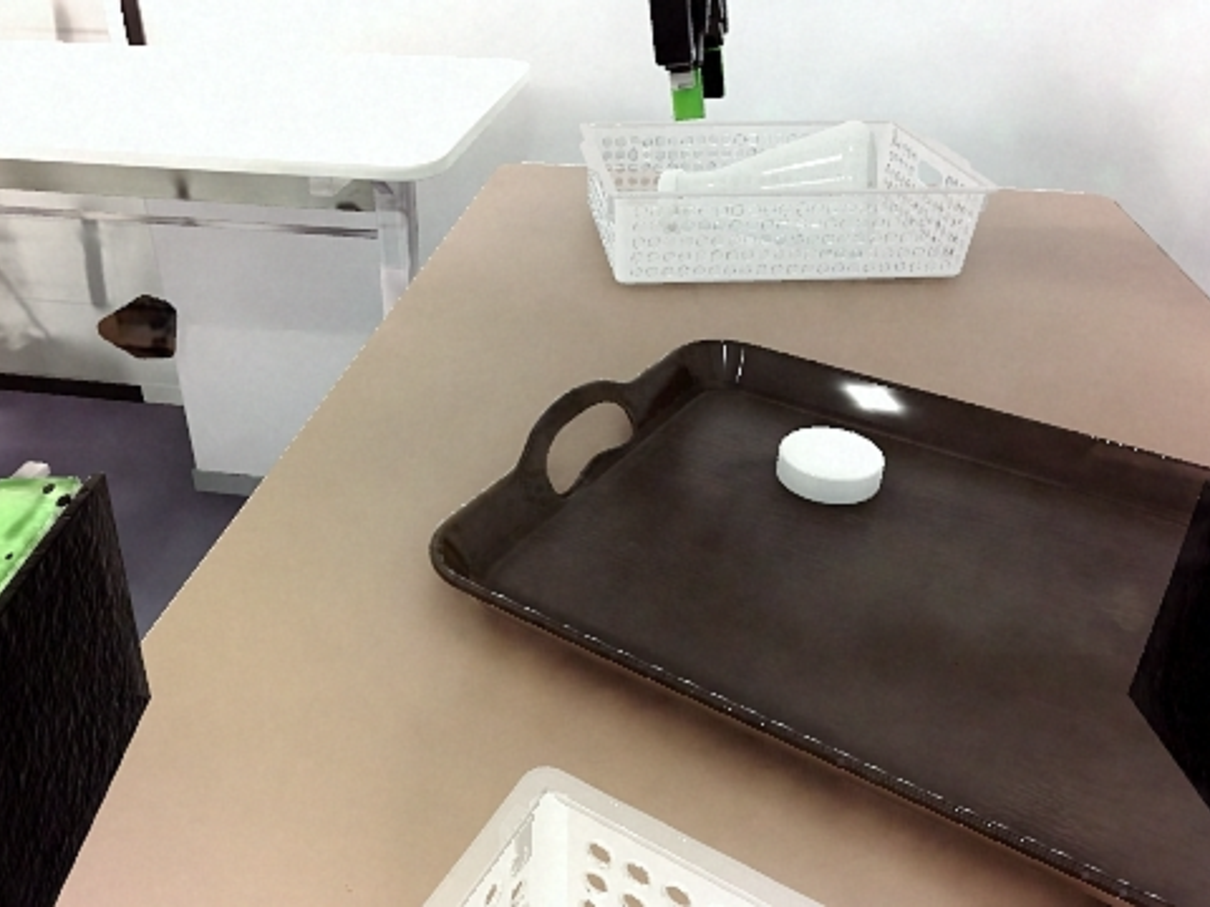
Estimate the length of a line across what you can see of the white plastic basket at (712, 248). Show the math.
Actual size ≈ 30.1 cm
Edges: (589, 202), (988, 197)
Size in pixels = √((988 − 589)² + (202 − 197)²) = 399 px
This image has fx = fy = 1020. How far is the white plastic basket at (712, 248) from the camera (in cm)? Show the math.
Depth = focal length × actual size ÷ size in pixels = 1020 × 30.1 ÷ 399 = 76.9 cm
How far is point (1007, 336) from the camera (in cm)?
70.8
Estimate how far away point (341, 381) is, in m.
0.648
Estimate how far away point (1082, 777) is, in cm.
37.2
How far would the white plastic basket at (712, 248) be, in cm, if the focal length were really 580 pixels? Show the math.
Depth = focal length × actual size ÷ size in pixels = 580 × 30.1 ÷ 399 = 43.8 cm
